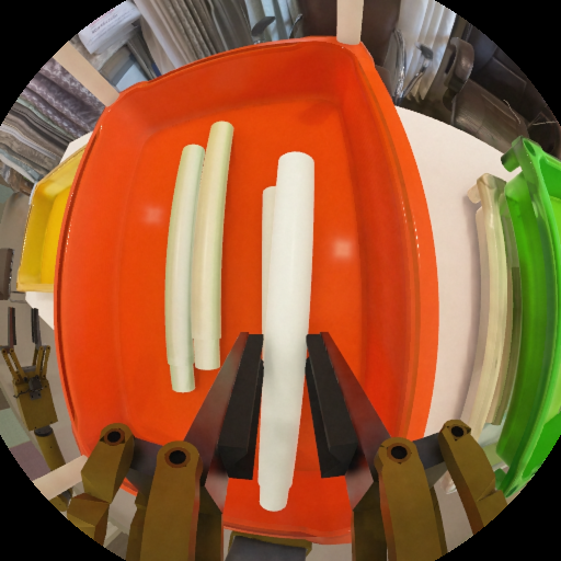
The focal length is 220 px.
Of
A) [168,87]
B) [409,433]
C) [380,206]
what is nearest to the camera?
[409,433]

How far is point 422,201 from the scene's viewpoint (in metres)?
0.093

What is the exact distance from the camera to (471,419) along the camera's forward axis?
162 mm

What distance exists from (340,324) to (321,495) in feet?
0.511

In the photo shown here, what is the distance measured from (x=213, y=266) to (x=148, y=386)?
5.98 inches

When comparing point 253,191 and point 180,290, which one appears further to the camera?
point 253,191

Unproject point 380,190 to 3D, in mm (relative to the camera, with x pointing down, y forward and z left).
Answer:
(-58, 124, -65)

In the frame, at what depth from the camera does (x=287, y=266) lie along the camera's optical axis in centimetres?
10.5

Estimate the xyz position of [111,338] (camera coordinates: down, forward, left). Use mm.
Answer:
(64, 188, 187)

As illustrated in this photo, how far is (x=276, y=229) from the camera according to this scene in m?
0.112

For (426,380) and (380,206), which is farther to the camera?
(380,206)

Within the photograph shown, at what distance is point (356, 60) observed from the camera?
11.0cm

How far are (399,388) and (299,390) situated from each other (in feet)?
0.181

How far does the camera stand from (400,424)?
0.090m

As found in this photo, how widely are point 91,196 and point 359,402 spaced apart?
273 millimetres

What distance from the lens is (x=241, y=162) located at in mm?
193

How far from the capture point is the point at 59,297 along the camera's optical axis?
13.7cm

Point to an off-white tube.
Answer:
(204,252)
